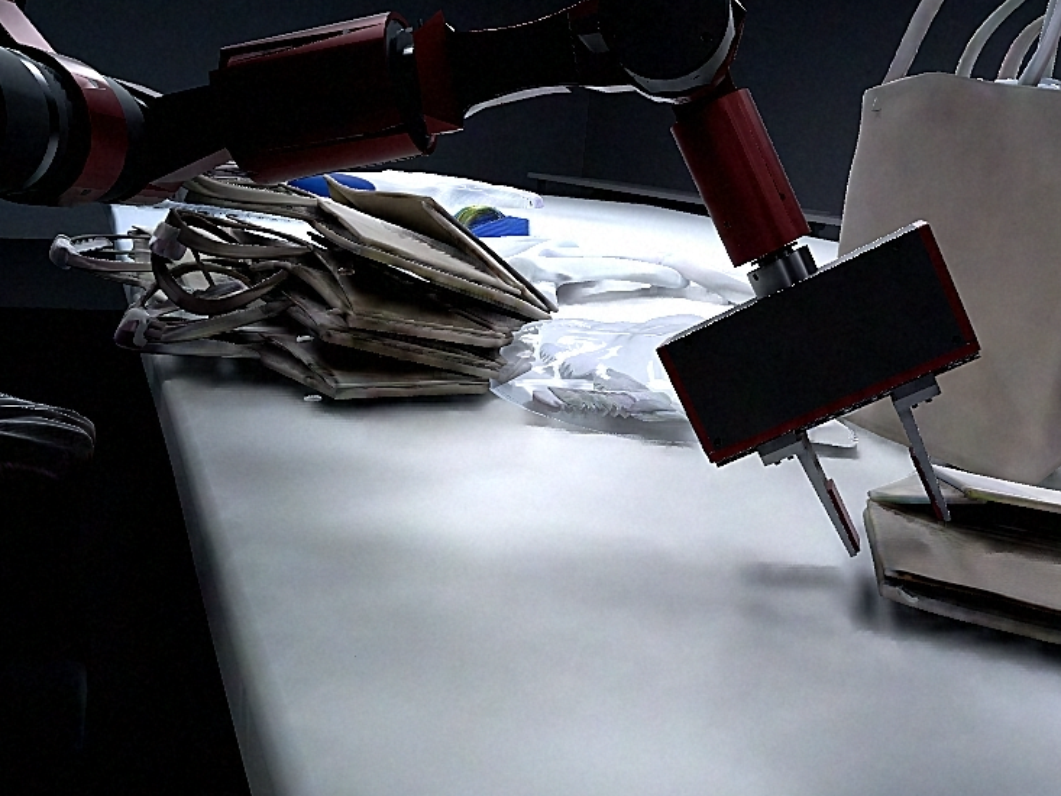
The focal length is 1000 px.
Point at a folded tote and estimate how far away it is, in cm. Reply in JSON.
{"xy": [407, 301], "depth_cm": 82.7}
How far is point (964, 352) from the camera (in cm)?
53.0
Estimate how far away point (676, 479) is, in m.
0.729
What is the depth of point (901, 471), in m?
0.821
